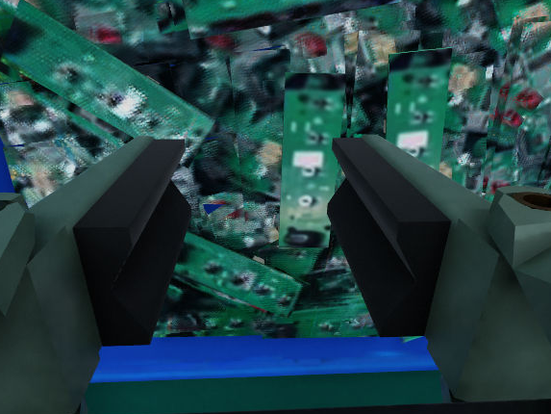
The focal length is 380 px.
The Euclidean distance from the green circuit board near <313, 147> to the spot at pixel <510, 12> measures 10 centimeters.
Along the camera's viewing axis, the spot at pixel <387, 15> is 17 centimeters out.
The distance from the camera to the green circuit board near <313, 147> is 18 centimeters.
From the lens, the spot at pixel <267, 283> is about 20 centimeters away.
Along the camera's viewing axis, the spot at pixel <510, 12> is 17 centimeters out.
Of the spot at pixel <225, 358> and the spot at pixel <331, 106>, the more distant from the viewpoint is the spot at pixel <225, 358>.
